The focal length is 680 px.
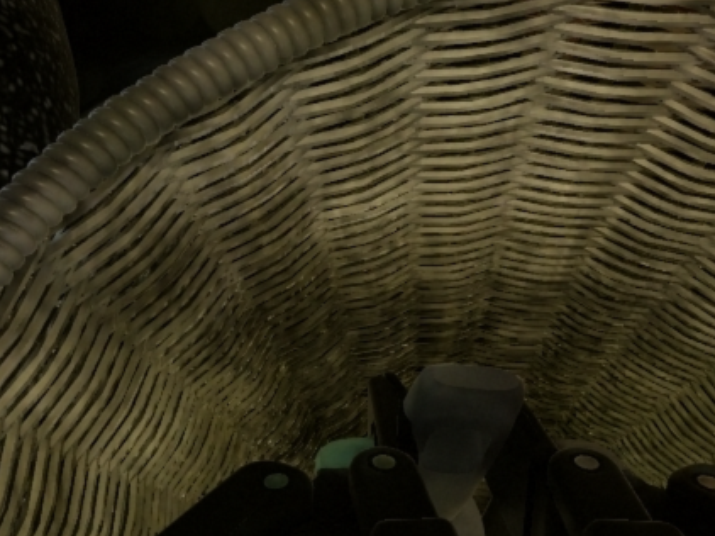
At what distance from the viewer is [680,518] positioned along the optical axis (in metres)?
0.115

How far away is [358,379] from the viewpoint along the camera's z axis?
1.009ft

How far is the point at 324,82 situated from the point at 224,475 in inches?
6.11

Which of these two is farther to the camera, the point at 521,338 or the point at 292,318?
the point at 521,338

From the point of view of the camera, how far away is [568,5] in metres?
0.163

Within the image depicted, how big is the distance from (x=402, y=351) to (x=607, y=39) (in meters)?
0.167

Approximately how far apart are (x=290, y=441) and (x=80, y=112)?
296mm

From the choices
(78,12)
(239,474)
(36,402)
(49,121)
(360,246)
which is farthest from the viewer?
(78,12)

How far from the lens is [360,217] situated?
0.701ft

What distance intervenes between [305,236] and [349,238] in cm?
1.9

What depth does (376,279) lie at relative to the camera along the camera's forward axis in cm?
24.9

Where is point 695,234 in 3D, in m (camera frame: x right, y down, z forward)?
(0.105, -0.010, 0.220)

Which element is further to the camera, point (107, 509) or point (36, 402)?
point (107, 509)

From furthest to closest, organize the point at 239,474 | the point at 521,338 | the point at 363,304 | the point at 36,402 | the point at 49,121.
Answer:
the point at 49,121, the point at 521,338, the point at 363,304, the point at 36,402, the point at 239,474

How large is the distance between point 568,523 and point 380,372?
0.200 meters

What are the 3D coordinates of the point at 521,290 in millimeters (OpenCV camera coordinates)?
(62, 9, 266)

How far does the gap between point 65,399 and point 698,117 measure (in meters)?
0.175

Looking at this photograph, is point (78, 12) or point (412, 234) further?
point (78, 12)

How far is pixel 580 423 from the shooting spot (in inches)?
13.16

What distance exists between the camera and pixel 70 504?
170mm

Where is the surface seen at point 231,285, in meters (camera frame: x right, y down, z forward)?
(-0.038, 0.005, 0.205)

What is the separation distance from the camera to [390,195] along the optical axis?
8.27 inches

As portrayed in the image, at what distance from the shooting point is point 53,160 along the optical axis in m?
0.130
